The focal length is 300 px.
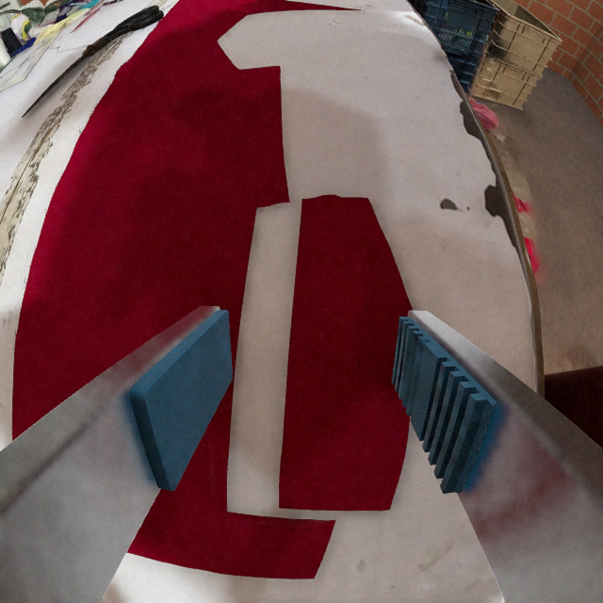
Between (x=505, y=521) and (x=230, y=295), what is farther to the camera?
(x=230, y=295)

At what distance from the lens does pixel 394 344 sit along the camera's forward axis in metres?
0.132

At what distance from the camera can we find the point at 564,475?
0.019 metres

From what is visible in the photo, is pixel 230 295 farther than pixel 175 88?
No

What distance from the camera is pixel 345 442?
12.2 cm

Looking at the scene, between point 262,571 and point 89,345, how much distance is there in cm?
14.9

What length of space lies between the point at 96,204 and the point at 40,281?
66 millimetres

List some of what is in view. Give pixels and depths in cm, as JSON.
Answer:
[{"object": "dark metal scissors", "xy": [144, 17], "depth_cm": 26.2}]

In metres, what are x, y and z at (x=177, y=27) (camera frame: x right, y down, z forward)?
(-0.157, -0.347, 0.248)

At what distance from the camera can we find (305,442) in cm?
12.3

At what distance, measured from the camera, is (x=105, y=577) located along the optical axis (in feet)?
0.072

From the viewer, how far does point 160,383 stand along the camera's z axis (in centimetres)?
4.2

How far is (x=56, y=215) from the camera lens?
0.165 m

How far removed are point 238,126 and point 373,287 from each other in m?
0.140

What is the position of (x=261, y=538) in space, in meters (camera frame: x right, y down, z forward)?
(-0.019, 0.111, 0.110)

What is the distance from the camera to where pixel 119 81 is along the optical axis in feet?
0.703

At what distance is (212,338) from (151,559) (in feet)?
0.474

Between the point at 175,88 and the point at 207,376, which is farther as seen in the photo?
the point at 175,88
